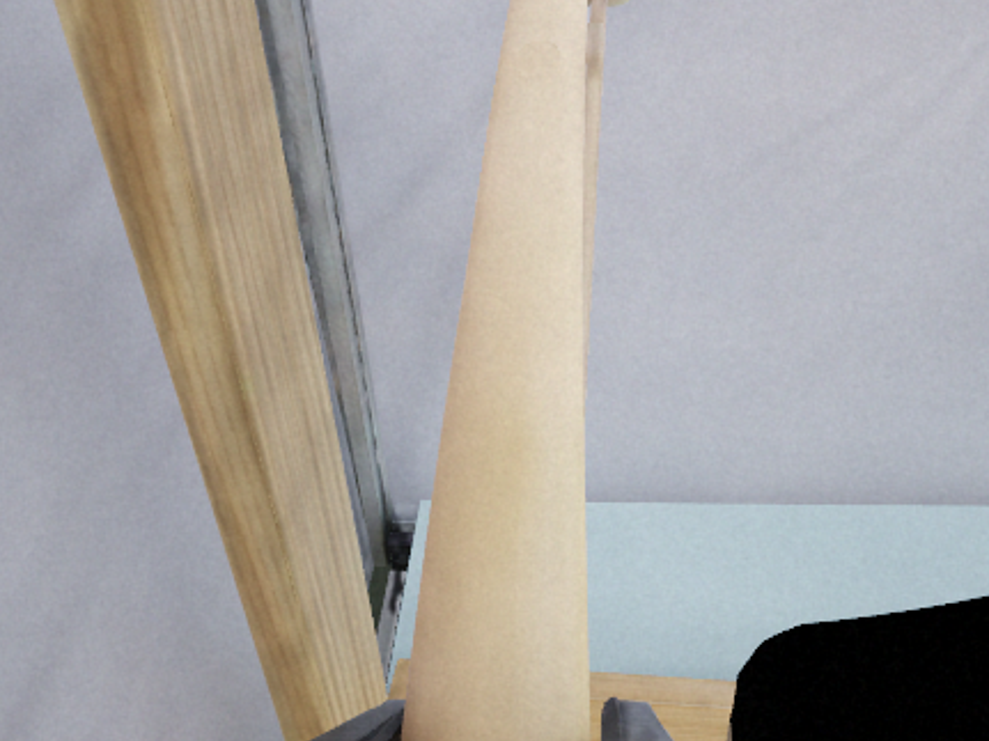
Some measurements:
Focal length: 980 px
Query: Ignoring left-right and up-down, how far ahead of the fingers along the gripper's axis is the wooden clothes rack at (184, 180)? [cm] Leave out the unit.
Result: 10.0
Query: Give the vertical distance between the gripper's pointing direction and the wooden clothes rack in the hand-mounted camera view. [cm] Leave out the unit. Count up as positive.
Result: 2.2
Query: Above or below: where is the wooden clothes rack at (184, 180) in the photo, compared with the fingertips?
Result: above
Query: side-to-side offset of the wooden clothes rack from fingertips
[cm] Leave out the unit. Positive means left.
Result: 7.4
